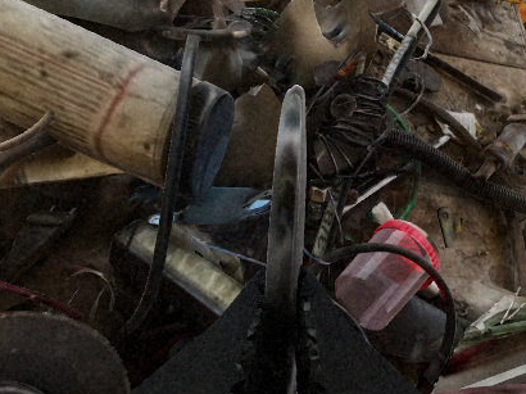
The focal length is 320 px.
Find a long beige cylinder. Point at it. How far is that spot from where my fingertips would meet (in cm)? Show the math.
Where the fingertips would meet: pixel (284, 285), depth ≈ 9.8 cm
Long beige cylinder: pixel (4, 73), depth ≈ 13.4 cm
Forward = object depth − fingertip depth = 13.4 − 9.8 = 3.6 cm
Right of the fingertips ≈ -11.8 cm
Down from the fingertips ≈ -7.5 cm
Total distance = √(forward² + right² + down²) = √(3.6² + (-11.8)² + (-7.5)²) = 14.4 cm
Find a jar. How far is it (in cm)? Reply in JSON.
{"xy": [371, 294], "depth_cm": 19.0}
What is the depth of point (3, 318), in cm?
11.3
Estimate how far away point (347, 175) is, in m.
0.23
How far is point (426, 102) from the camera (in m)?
0.32
